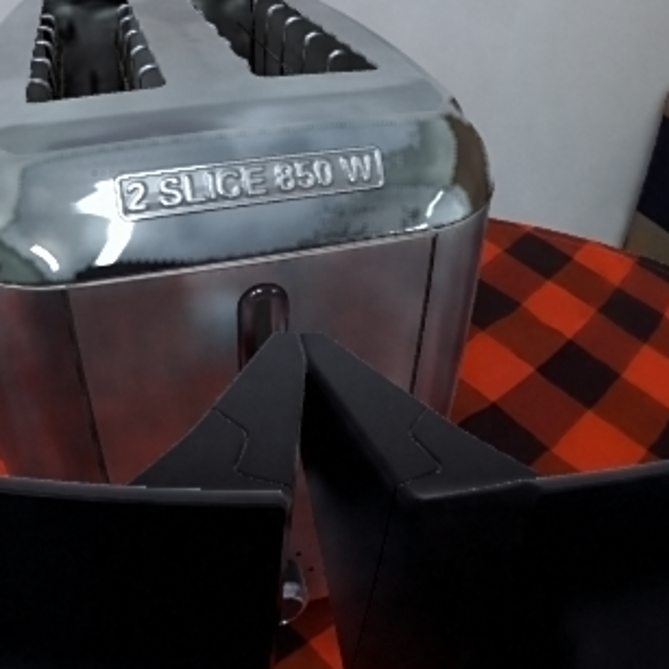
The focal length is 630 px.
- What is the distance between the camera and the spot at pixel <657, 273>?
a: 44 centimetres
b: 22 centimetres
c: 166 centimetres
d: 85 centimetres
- a
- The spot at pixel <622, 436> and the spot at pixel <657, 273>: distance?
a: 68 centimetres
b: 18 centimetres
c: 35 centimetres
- b
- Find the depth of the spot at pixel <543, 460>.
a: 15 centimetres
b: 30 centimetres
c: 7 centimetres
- b
